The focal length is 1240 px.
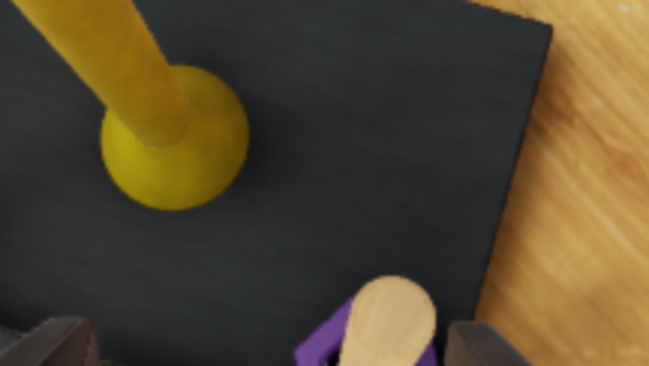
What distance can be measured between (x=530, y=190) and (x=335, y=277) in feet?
0.162

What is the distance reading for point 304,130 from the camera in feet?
0.876

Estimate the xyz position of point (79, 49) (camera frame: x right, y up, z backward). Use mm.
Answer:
(-33, 18, -168)

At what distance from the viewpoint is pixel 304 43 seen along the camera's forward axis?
0.270 meters

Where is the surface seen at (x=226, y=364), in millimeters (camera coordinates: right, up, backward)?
(-20, -38, -260)

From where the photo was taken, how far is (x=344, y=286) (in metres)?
0.262

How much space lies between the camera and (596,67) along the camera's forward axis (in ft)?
0.921

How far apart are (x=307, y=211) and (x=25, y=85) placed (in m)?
0.068

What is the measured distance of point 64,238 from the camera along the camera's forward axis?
0.867 ft

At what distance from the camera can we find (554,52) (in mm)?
281

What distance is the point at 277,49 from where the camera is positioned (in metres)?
0.270

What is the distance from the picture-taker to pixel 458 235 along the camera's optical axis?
0.263 m

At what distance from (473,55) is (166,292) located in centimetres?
8.3

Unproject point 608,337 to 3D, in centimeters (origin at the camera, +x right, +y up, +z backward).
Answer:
(6.2, -3.3, -27.2)

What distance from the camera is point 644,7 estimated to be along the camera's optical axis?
11.13 inches
